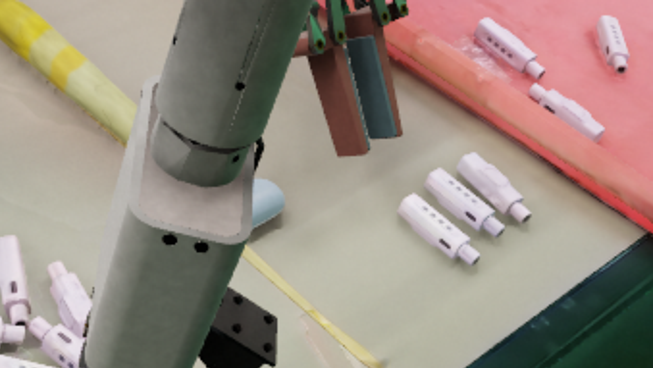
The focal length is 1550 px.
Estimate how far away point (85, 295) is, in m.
0.786
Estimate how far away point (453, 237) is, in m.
0.914
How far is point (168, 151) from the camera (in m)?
0.539
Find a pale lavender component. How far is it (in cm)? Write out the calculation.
Location: (501, 37)
Edges: (478, 23), (543, 75)
Apparent size = sqrt((543 - 478)**2 + (75 - 23)**2) = 83 px
Actual size ~ 5.9 cm
Distance from the camera = focal length * actual size / apparent size = 1550 * 5.9 / 83 = 110.2 cm
